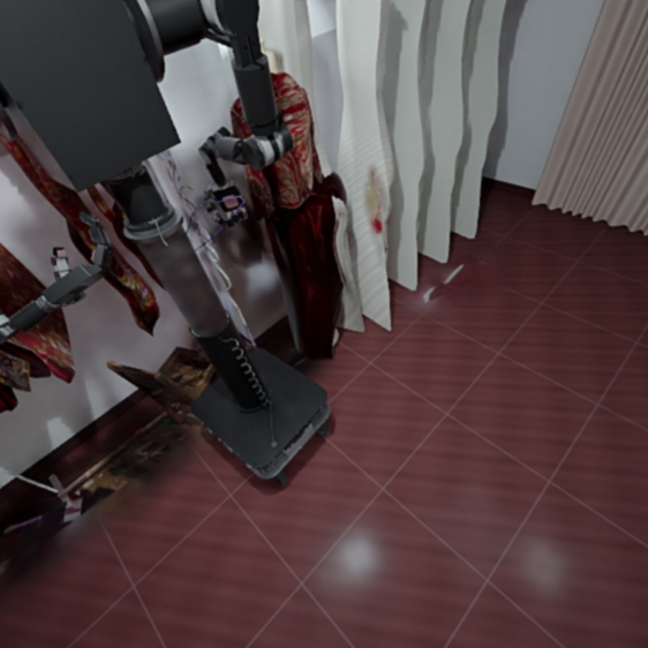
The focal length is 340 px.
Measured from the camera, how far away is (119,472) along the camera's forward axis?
1.99 m

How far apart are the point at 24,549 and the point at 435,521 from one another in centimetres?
221.9

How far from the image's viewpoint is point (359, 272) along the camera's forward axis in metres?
2.41

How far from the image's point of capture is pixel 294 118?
4.955ft

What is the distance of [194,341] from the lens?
8.139 ft

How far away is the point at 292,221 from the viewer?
5.708ft

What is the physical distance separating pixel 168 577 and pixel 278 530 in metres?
0.58

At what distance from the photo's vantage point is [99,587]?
156.5 centimetres

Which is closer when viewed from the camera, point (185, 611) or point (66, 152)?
point (66, 152)

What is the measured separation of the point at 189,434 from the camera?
2115mm

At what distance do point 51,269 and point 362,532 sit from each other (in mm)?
1995

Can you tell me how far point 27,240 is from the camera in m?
1.60

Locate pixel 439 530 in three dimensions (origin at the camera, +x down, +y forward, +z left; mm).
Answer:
(1025, 1544, -572)

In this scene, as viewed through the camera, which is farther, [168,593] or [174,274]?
[168,593]

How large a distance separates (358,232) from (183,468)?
179.4 cm

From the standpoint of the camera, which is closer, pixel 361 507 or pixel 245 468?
pixel 361 507

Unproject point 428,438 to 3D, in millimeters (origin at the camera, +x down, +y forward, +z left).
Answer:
(675, 1883, -605)

